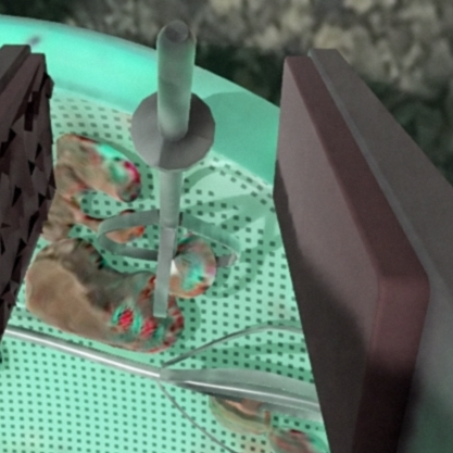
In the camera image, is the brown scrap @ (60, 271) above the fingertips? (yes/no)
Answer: No.
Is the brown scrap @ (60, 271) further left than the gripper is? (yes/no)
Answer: Yes.
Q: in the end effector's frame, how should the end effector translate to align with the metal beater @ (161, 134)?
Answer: 0.002 m to the left / 0.011 m down.
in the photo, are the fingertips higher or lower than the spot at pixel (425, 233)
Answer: Higher.
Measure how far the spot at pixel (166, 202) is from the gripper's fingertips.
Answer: 0.078 m.
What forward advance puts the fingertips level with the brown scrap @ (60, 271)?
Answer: 0.140 m.
